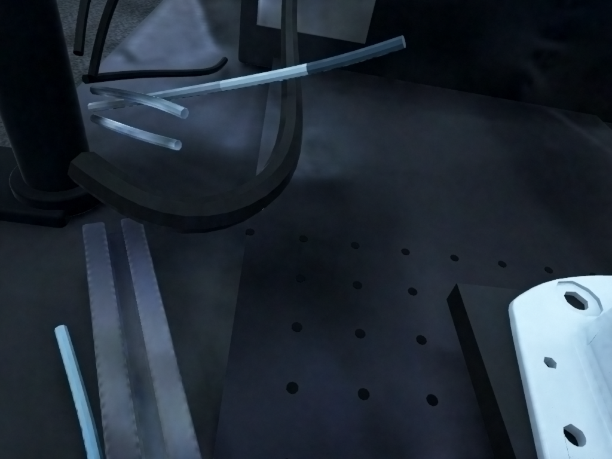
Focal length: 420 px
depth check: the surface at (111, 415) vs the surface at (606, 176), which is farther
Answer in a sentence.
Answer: Measured from the camera, the farther of the surface at (111, 415) and the surface at (606, 176) is the surface at (606, 176).
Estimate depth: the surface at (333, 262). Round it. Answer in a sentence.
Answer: The depth of the surface at (333, 262) is 19 centimetres.
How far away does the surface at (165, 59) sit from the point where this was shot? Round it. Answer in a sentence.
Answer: The distance between the camera and the surface at (165, 59) comes out to 35 centimetres.
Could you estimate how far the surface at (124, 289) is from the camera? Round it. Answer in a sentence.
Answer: Relative to the camera, the surface at (124, 289) sits at a depth of 16 centimetres.
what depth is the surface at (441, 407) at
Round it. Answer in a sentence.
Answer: The distance between the camera and the surface at (441, 407) comes out to 15 centimetres.
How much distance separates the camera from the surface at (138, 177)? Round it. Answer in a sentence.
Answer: From the viewpoint of this photo, the surface at (138, 177) is 23 centimetres away.
